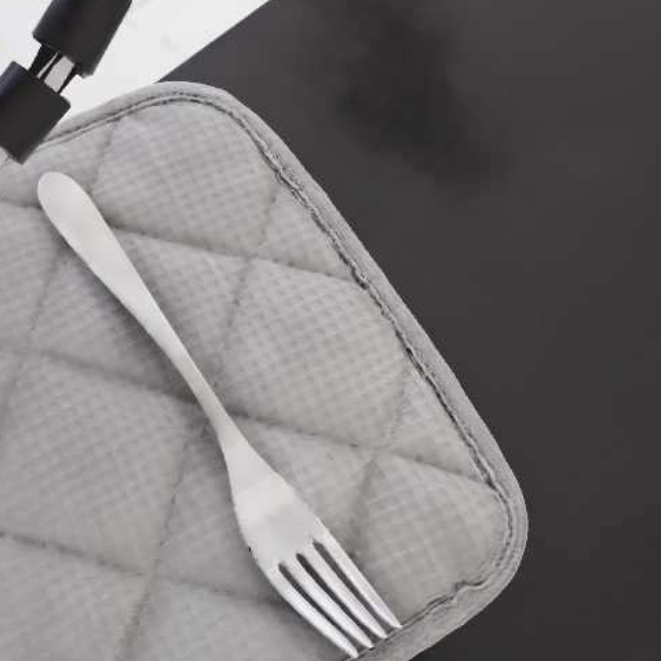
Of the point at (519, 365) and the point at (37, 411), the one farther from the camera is the point at (519, 365).
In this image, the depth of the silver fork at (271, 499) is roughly 41.0 cm.
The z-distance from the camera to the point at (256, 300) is 44.0 cm.
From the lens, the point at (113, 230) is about 44.9 cm away.
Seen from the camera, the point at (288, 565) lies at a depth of 40.1 cm.
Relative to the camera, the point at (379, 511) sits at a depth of 41.7 cm.
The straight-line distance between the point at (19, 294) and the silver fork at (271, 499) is 10.0 cm.
